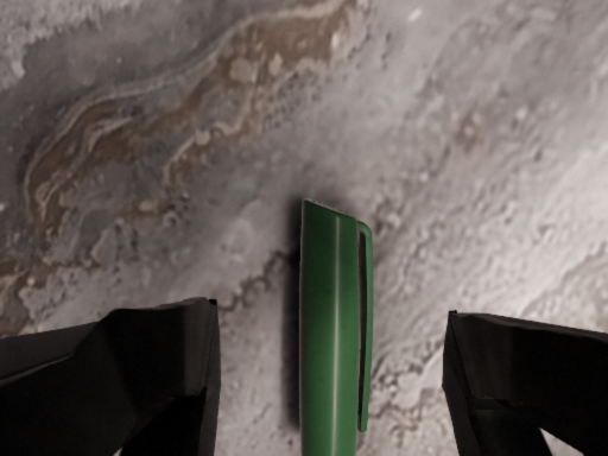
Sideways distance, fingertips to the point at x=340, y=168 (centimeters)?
0.4 centimetres to the right

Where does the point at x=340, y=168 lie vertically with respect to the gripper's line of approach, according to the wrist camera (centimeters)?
1.9 centimetres up

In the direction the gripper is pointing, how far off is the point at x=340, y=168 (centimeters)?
~4.7 centimetres

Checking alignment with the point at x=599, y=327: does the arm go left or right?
Right

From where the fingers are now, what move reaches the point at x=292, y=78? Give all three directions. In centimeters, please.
0.7 centimetres to the left, 3.7 centimetres up, 4.9 centimetres forward

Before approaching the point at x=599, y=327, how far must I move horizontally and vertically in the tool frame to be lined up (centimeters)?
6.4 centimetres to the right, 1.8 centimetres down

